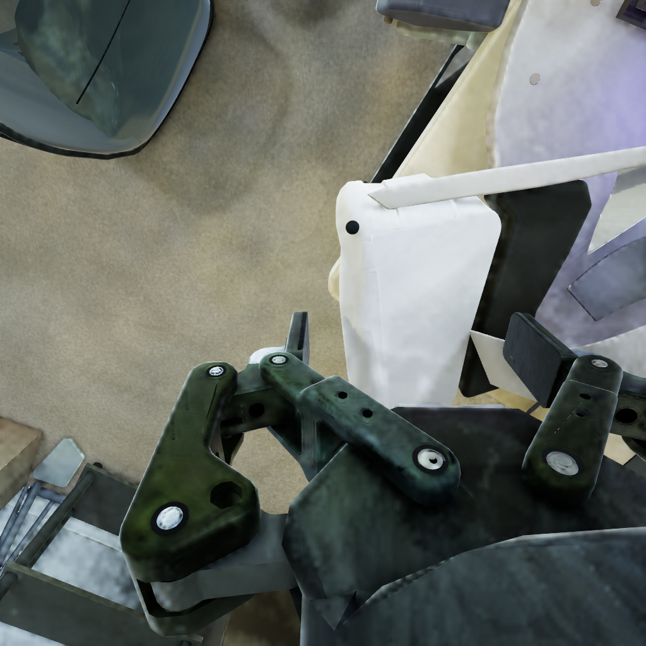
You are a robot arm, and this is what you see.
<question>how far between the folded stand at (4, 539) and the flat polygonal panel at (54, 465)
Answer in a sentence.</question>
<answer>That's roughly 0.250 metres.</answer>
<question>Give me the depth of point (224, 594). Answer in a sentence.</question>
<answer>It's 0.069 metres away.</answer>
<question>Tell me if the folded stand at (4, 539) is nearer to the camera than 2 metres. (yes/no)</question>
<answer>yes</answer>
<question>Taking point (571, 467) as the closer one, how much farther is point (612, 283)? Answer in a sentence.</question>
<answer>It's 0.142 metres farther away.</answer>
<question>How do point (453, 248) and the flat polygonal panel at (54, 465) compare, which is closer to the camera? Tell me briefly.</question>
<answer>Closer: point (453, 248)</answer>
